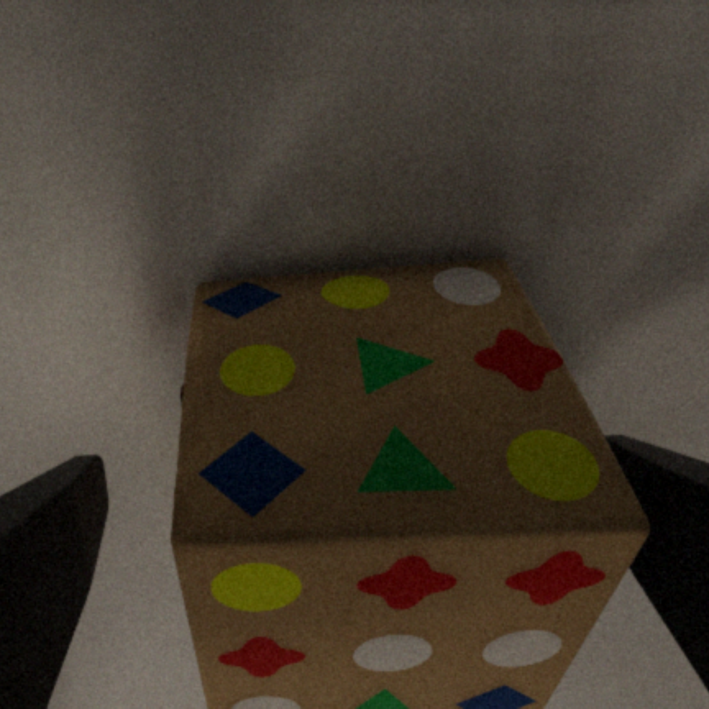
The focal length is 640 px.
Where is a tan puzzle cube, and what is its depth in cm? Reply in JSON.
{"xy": [311, 539], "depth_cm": 7.3}
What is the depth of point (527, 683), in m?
0.099
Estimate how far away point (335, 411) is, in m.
0.087
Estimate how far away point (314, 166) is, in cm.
10.2
